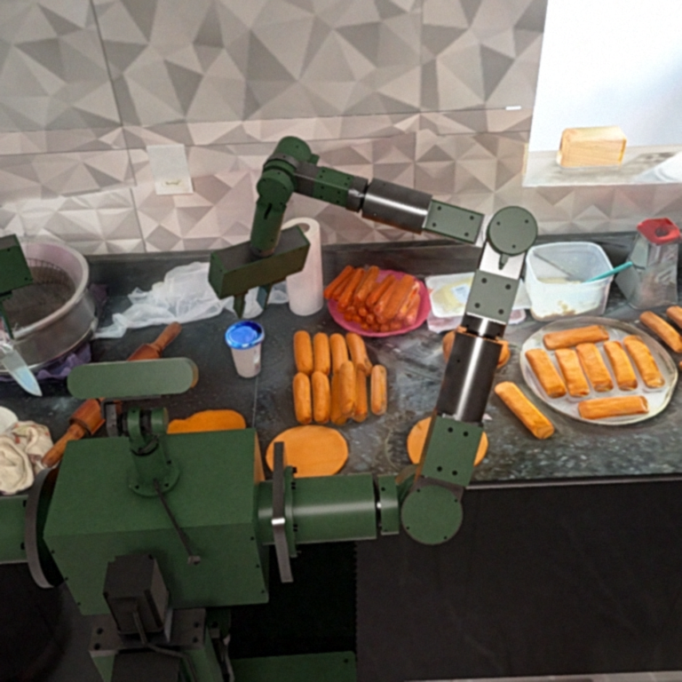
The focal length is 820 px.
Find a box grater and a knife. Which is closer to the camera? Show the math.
Box grater: pixel (650, 278), depth ≈ 171.8 cm
Knife: pixel (11, 365), depth ≈ 127.3 cm
Comparison: 127.3 < 171.8
Closer to the camera: knife
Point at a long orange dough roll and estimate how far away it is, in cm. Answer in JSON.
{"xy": [540, 426], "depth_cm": 149.8}
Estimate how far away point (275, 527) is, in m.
1.07
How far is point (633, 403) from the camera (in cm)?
152.6
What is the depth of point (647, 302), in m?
1.75
